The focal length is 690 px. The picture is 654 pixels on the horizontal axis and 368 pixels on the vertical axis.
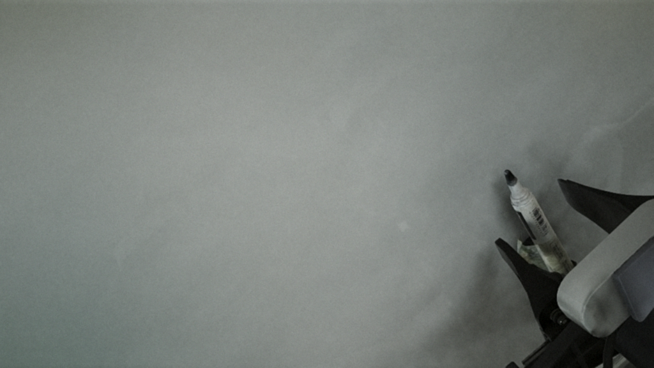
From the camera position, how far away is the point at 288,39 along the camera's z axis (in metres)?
0.351

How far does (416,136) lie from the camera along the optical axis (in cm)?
40.6

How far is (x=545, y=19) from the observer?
1.340 ft

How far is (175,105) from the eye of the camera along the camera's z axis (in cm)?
34.2

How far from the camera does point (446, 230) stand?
0.444 metres

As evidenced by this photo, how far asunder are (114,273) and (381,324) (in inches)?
7.07

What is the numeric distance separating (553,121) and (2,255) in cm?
33.1

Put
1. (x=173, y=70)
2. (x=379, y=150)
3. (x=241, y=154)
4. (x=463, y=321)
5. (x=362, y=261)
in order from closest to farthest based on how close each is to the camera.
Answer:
(x=173, y=70)
(x=241, y=154)
(x=379, y=150)
(x=362, y=261)
(x=463, y=321)

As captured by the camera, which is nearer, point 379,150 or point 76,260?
point 76,260

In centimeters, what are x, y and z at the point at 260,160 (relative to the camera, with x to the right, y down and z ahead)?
(-3.6, -1.3, 37.3)

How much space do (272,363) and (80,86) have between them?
0.209 metres

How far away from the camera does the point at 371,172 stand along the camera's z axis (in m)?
0.403

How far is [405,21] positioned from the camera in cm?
37.3

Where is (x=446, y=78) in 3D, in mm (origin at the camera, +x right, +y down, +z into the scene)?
(69, -61, 398)

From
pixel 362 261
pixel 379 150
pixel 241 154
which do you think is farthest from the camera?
pixel 362 261

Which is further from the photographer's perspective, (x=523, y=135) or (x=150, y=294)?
(x=523, y=135)

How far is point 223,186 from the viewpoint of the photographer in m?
0.370

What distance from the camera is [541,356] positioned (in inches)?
14.67

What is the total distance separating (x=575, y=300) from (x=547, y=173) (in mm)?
168

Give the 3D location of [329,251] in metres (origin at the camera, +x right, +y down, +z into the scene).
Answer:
(0.002, 0.041, 0.415)

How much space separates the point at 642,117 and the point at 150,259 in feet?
1.113

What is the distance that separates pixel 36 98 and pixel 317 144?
0.477 ft

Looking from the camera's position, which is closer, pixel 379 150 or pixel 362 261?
pixel 379 150
